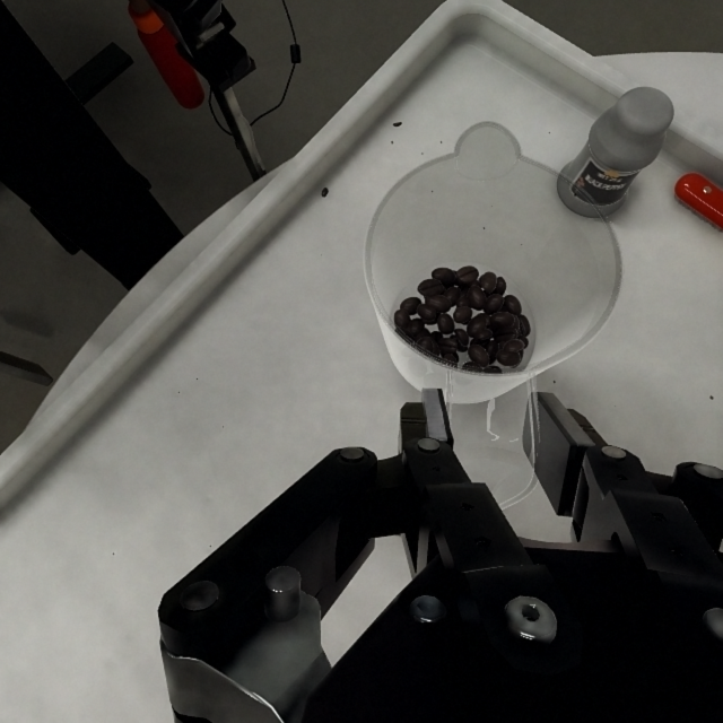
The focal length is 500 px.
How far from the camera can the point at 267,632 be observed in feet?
0.254

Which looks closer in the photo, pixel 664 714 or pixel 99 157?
pixel 664 714

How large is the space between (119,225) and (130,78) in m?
1.118

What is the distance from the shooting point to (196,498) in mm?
280

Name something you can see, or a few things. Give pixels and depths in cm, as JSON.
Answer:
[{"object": "grey pepper shaker", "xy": [633, 127], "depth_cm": 25.2}, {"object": "red handled knife", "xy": [710, 194], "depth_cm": 30.4}]

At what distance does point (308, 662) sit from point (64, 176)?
14.41 inches

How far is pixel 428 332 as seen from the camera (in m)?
0.238

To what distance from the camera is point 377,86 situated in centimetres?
31.5

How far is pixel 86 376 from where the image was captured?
27.4 cm

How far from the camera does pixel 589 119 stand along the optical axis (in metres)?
0.334

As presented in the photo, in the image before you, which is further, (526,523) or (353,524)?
(526,523)

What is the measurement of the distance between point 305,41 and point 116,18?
1.663ft

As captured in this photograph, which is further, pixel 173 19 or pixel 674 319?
pixel 674 319

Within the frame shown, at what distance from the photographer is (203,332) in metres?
0.305

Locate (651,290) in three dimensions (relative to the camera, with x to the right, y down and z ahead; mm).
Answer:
(175, -43, 302)

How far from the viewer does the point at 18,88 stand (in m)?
0.278

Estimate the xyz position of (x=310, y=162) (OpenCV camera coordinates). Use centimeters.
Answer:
(-3.1, -12.2, 30.4)

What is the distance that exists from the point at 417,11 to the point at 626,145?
1286 mm
